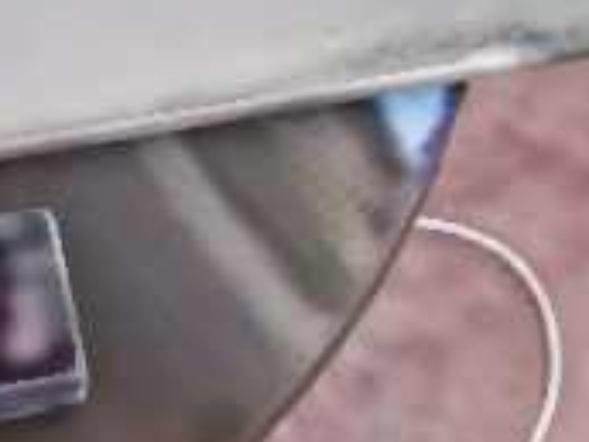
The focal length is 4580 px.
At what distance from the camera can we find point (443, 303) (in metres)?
1.692

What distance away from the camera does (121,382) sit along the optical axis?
3.618ft

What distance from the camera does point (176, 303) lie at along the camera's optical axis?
3.653 feet

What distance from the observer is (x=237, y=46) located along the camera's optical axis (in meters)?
1.138

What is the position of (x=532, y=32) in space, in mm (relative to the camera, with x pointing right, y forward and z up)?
(59, 1141, 47)

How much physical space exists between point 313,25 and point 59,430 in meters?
0.124

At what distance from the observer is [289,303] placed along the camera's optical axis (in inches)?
43.86

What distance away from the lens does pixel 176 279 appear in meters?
1.116

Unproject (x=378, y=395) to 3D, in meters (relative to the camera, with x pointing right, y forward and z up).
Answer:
(0.031, 1.673, -0.064)

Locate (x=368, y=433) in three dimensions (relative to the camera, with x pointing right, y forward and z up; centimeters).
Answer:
(2.7, 166.6, -7.7)

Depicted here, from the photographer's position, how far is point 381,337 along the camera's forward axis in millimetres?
1685

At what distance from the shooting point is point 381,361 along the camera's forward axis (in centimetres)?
168.0

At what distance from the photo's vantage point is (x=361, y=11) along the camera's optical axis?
114.3cm
